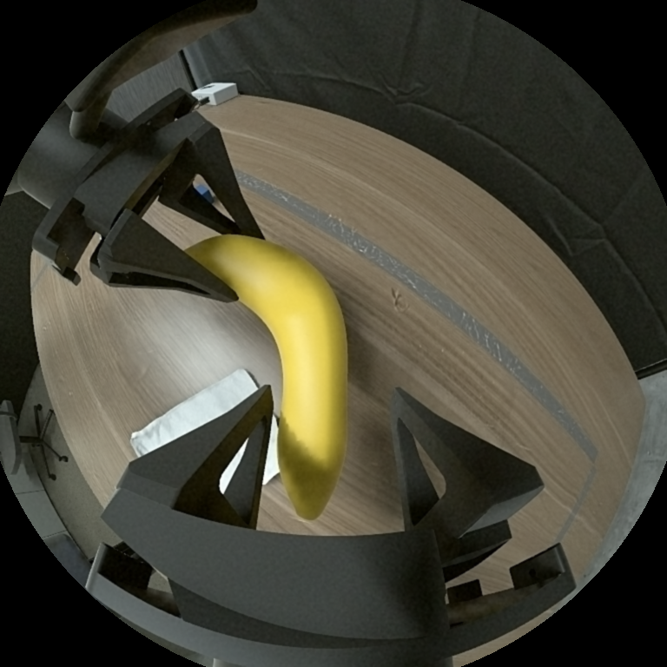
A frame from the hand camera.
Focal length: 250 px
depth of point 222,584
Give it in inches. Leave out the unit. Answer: 0.9
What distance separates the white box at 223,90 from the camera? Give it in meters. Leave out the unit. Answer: 0.367
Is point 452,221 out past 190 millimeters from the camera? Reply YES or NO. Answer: YES
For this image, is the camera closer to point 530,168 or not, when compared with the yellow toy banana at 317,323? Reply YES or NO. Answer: NO
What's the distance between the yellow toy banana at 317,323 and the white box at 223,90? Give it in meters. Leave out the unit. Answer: 0.733
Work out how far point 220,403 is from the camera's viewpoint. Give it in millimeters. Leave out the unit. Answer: 206
